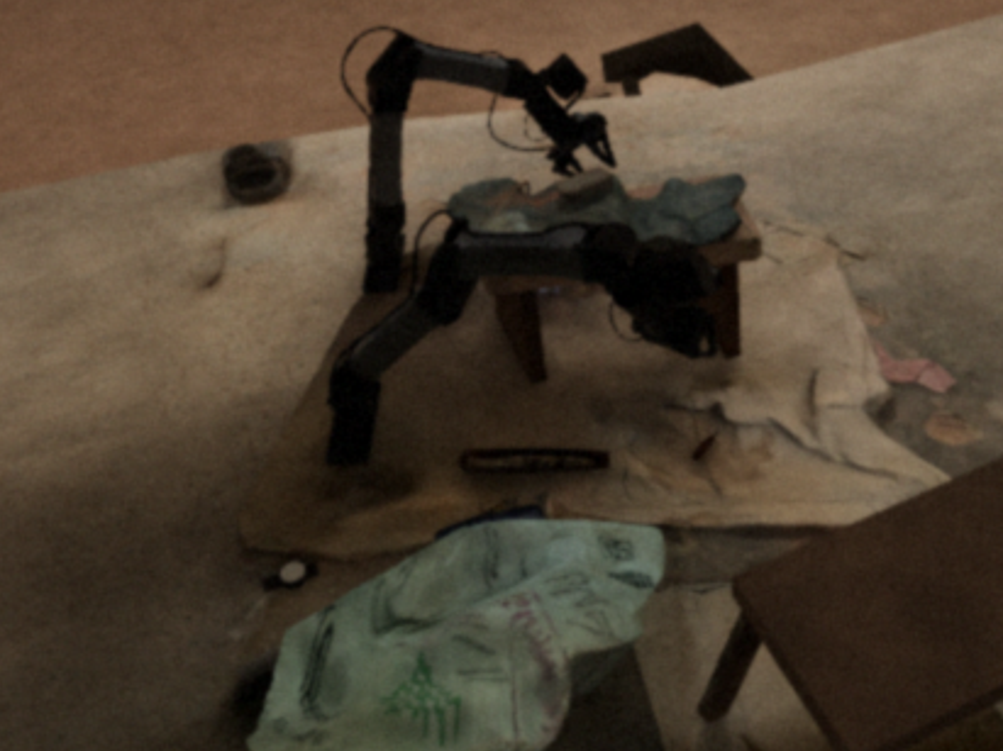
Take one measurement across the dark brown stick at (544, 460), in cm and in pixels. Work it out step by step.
Physical span ≈ 22.8 cm
Opposite edges: (459, 460), (610, 460)
Span in the image = 610 − 459 = 151 px
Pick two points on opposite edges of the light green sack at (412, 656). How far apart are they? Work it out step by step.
Physical span ≈ 45.8 cm
Opposite edges: (273, 675), (643, 626)
Span in the image = √((643 − 273)² + (675 − 626)²) = 373 px
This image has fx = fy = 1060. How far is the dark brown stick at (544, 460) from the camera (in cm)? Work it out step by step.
Depth = focal length × physical span ÷ span in the image = 1060 × 22.8 ÷ 151 = 160.1 cm
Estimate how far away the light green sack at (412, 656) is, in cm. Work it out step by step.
Depth = focal length × physical span ÷ span in the image = 1060 × 45.8 ÷ 373 = 130.2 cm
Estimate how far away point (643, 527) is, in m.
1.461
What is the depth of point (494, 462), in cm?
161.0
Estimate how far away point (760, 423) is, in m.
1.638
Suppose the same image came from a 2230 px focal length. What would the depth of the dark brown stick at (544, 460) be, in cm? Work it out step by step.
Depth = focal length × physical span ÷ span in the image = 2230 × 22.8 ÷ 151 = 336.7 cm
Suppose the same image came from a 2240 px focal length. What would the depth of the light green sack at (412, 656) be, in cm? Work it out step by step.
Depth = focal length × physical span ÷ span in the image = 2240 × 45.8 ÷ 373 = 275.0 cm
